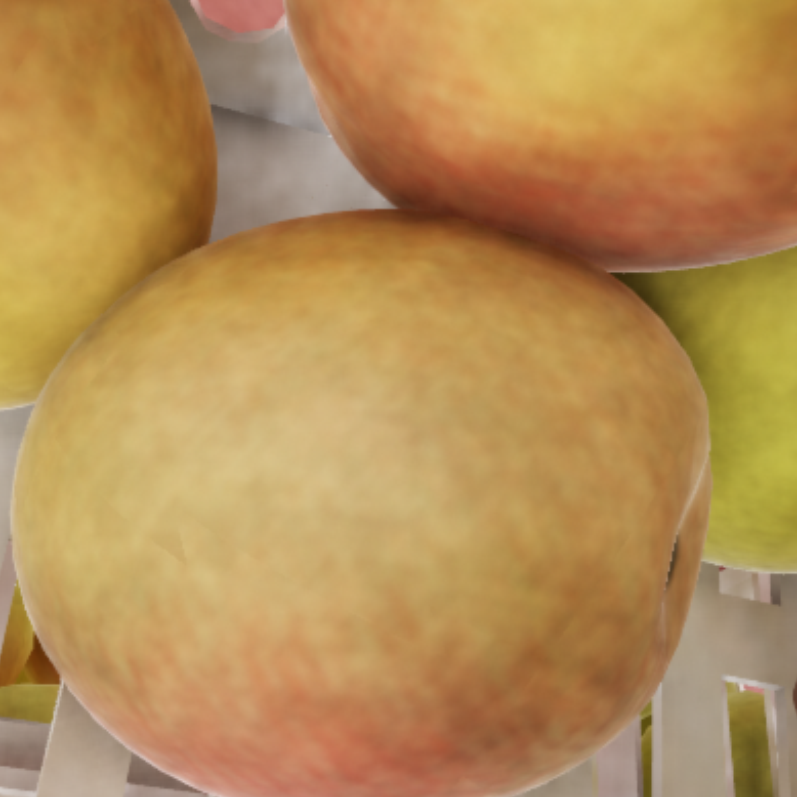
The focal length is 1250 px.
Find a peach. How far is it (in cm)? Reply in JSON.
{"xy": [390, 459], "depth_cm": 8.6}
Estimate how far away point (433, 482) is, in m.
0.09
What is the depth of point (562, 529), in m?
0.09
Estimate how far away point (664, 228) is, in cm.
9.6
